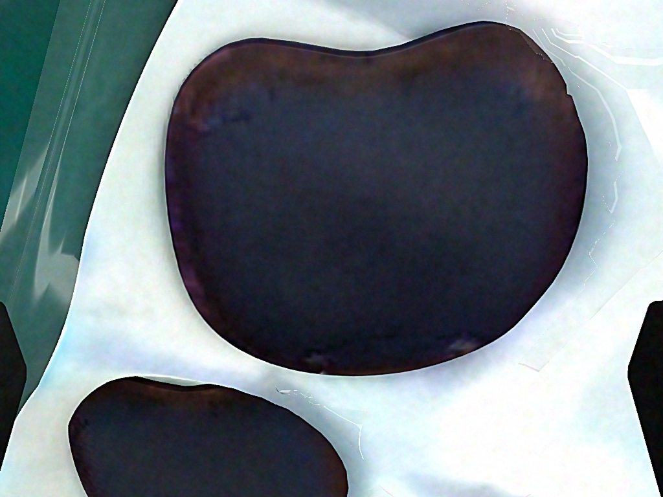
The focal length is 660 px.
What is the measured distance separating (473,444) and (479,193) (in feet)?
0.232

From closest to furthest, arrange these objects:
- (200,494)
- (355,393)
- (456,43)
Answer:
(456,43), (355,393), (200,494)

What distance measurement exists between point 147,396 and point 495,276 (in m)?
0.090

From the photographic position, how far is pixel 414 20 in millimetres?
109

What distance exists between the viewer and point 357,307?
13.4cm

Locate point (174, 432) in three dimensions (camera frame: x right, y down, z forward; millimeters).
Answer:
(-40, 46, 166)

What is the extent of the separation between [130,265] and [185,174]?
0.027m

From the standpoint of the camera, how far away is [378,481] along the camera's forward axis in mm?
171

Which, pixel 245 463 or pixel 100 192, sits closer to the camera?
pixel 100 192

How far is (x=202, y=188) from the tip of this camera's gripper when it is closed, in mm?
45

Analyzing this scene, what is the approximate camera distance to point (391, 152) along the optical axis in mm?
116

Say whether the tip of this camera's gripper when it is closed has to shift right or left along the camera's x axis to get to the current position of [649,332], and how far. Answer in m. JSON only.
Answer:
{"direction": "right", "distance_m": 0.044}

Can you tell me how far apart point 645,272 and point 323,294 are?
0.209 ft

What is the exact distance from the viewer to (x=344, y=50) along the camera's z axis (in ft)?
0.363

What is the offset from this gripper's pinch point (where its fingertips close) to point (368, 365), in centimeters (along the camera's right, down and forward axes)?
(0.9, 1.3, 5.2)

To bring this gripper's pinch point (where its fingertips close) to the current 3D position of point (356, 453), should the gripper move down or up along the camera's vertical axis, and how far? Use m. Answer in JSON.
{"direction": "down", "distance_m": 0.039}

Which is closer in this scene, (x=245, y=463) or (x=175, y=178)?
(x=175, y=178)

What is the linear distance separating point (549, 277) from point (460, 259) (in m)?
0.021

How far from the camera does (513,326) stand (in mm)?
141

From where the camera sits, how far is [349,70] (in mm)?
110

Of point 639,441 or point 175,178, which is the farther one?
point 639,441

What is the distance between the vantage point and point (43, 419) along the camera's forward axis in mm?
166

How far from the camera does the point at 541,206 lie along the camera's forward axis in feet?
0.401

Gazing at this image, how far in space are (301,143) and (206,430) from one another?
8.5cm

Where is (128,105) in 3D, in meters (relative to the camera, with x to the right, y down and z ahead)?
(-0.036, -0.026, 0.117)

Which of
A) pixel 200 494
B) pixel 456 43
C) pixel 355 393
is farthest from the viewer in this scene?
pixel 200 494

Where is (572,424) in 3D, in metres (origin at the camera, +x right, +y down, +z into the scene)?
(0.059, 0.043, 0.162)
